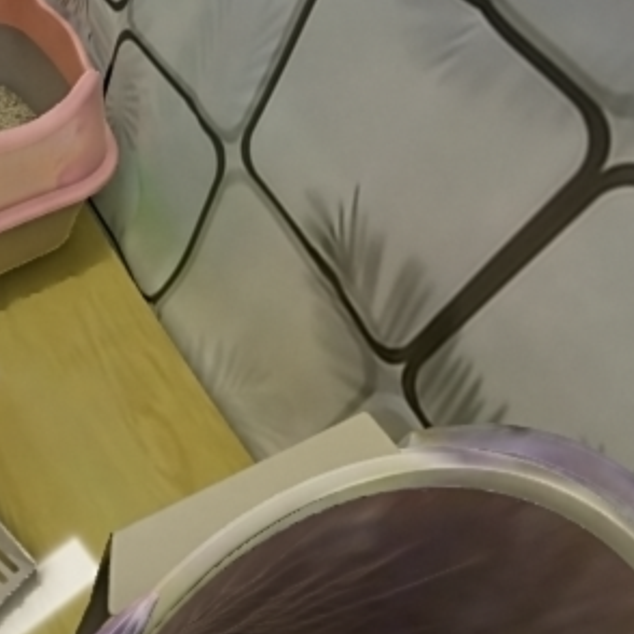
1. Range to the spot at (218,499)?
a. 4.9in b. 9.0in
a. 4.9in
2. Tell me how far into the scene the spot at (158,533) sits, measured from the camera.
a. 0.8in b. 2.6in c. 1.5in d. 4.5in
d. 4.5in
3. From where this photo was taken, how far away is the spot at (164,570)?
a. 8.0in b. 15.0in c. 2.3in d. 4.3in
d. 4.3in
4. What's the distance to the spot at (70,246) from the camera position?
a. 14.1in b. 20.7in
b. 20.7in
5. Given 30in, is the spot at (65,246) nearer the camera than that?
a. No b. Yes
b. Yes
